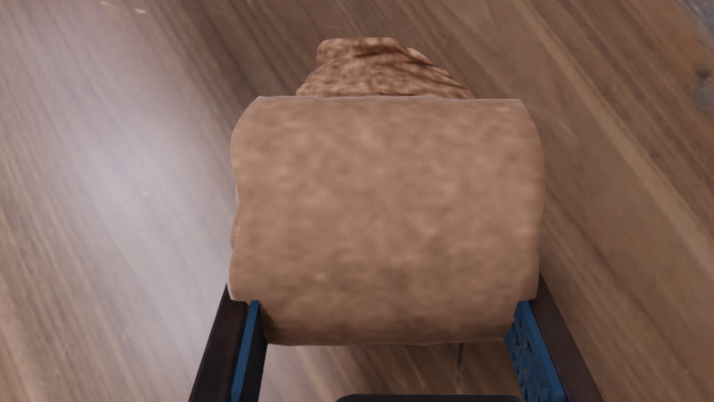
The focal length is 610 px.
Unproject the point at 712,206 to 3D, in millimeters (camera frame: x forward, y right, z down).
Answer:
(282, 162, 3)

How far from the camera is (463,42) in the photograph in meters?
0.300

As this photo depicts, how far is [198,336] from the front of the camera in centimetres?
26.3

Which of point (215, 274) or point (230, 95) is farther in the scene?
point (230, 95)

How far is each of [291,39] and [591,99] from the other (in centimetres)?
14.8

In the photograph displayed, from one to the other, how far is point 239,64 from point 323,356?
0.143m

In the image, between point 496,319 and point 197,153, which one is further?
point 197,153

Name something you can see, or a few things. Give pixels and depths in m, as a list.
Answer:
- tan bandage wrap [319, 231]: 0.142 m

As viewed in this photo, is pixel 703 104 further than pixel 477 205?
Yes

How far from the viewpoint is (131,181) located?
280 millimetres

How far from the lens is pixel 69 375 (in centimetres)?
25.9

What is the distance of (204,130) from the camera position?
28.6 cm

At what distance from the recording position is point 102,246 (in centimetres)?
27.2

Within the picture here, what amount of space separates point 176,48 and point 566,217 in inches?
7.93

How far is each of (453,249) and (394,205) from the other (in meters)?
0.017

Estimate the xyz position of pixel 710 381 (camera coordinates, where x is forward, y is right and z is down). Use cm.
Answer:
(26.3, 15.0, 7.7)

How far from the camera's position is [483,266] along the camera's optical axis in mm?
145

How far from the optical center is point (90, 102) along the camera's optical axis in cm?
28.9
